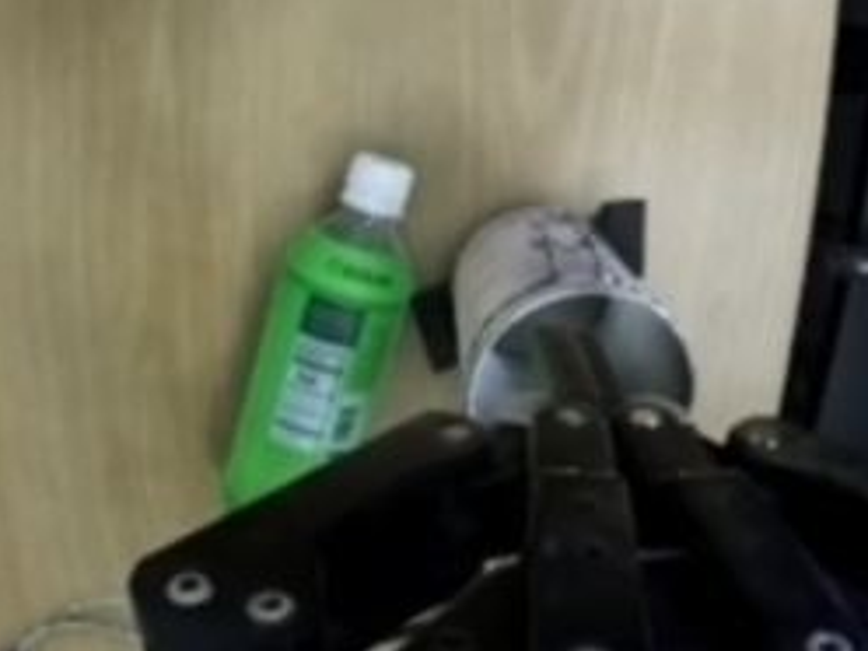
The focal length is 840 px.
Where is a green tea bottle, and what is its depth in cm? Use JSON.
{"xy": [316, 414], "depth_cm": 40.4}
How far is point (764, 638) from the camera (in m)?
0.08
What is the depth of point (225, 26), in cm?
40.3
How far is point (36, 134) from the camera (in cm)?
41.2
